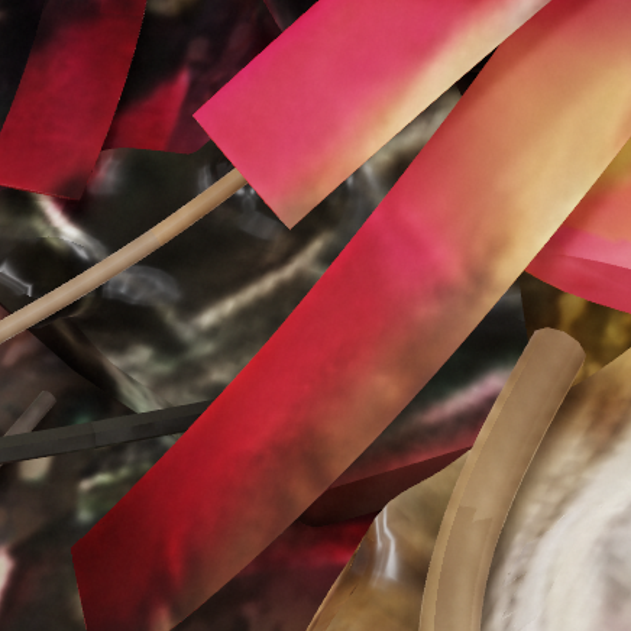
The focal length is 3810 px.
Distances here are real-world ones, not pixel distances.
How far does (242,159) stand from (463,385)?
0.319 feet

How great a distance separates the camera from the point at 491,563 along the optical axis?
0.620 meters

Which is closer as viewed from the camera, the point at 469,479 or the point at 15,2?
the point at 469,479

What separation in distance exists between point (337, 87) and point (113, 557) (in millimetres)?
102

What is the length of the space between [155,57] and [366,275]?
13.2cm

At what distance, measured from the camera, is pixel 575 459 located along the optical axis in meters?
0.632

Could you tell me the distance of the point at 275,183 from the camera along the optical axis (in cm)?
61.5

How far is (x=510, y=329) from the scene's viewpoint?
704 mm

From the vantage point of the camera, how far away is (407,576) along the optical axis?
2.030 feet

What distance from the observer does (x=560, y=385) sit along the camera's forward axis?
2.085ft

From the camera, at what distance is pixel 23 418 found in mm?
703

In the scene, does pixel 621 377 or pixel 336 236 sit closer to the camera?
pixel 621 377

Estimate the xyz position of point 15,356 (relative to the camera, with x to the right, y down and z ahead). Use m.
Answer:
(-0.056, 0.008, 0.716)

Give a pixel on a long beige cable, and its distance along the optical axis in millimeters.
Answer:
(51, 298), 683 millimeters

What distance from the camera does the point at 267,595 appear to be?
68.8 cm

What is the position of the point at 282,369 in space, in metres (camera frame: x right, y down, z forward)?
(-0.006, 0.009, 0.650)

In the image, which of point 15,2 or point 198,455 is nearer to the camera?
point 198,455

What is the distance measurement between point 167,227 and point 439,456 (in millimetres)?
64
